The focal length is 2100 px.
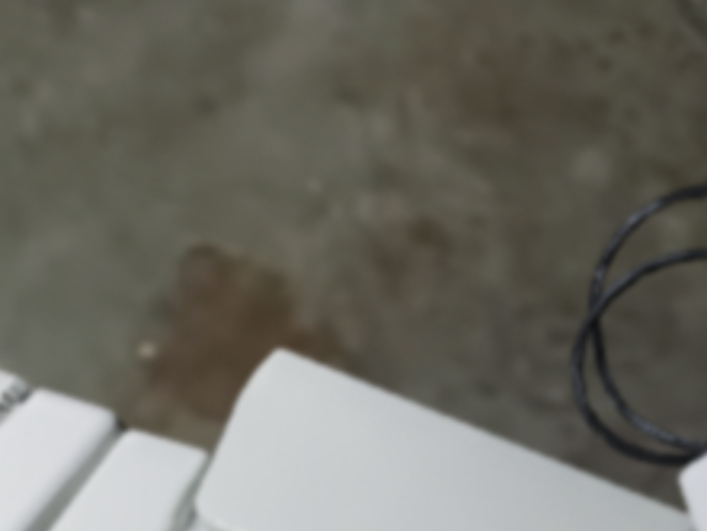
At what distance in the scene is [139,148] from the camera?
218.0cm

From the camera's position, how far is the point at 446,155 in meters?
2.096

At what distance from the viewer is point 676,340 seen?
6.448 feet

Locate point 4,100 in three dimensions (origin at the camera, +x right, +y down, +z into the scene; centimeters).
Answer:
(-37.1, -17.5, 224.0)

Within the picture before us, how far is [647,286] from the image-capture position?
199.3cm

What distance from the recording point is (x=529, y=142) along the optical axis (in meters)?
2.081

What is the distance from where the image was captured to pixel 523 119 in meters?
2.092

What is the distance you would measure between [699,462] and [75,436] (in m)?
0.382

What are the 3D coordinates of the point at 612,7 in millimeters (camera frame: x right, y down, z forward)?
(262, -260, 2118)

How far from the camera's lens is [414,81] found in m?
2.137

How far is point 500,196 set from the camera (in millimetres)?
2065

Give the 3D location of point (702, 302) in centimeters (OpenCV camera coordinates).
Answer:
(32.8, 3.5, 197.4)

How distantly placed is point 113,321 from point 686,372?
574mm

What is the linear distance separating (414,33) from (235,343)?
0.374 meters

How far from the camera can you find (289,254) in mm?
2093
